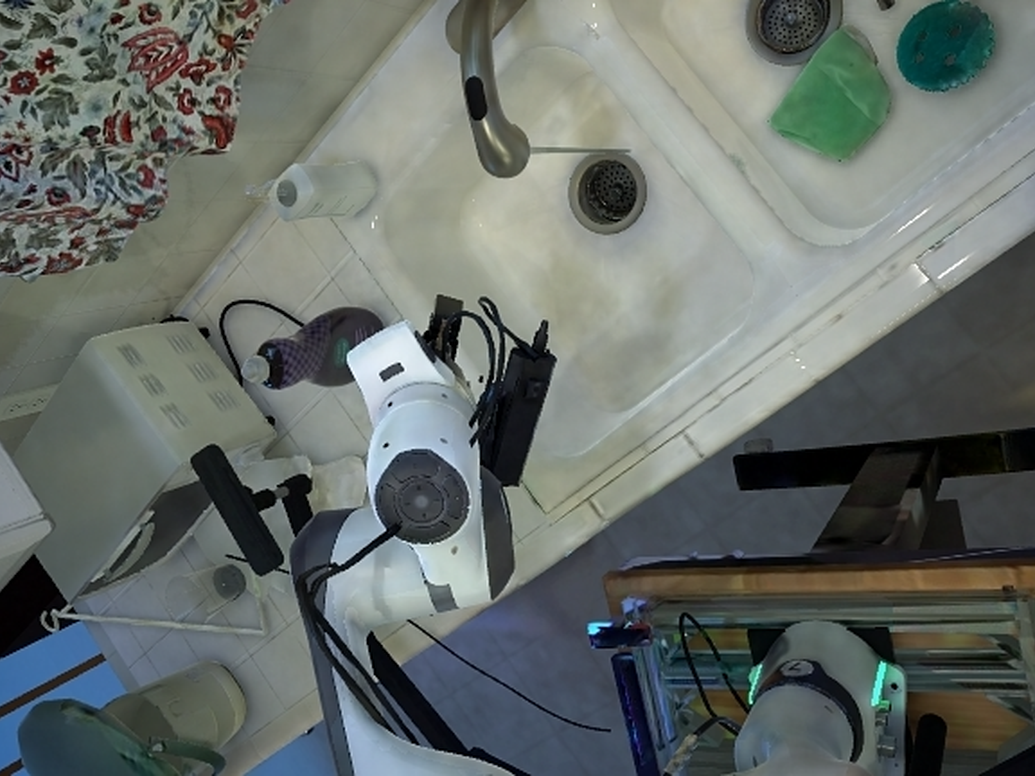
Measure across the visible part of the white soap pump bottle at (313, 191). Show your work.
Physical size ~ 6.8 cm
Endpoints: (311, 165), (315, 217)
Size in pixels = sqrt((315 - 311)**2 + (217 - 165)**2) = 52 px
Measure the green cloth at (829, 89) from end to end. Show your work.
Physical size ~ 11.3 cm
Endpoints: (803, 70), (880, 125)
Size in pixels = sqrt((880 - 803)**2 + (125 - 70)**2) = 95 px
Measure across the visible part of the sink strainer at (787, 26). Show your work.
Physical size ~ 8.3 cm
Endpoints: (756, 26), (826, 26)
Size in pixels = 826 - 756 = 70 px
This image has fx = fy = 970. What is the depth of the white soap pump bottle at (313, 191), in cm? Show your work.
Depth = focal length * physical size / size in pixels = 970 * 6.8 / 52 = 126.8 cm
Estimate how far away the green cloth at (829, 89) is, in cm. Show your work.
Depth = focal length * physical size / size in pixels = 970 * 11.3 / 95 = 115.4 cm
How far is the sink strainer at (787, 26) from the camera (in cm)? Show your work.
Depth = focal length * physical size / size in pixels = 970 * 8.3 / 70 = 115.0 cm
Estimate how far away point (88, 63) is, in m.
0.801
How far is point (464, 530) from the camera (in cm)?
71.5
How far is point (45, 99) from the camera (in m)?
0.797
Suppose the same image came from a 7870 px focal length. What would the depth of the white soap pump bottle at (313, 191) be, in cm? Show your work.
Depth = focal length * physical size / size in pixels = 7870 * 6.8 / 52 = 1029.2 cm
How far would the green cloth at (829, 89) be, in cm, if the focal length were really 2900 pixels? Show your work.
Depth = focal length * physical size / size in pixels = 2900 * 11.3 / 95 = 344.9 cm
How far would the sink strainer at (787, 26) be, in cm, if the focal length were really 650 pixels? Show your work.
Depth = focal length * physical size / size in pixels = 650 * 8.3 / 70 = 77.1 cm
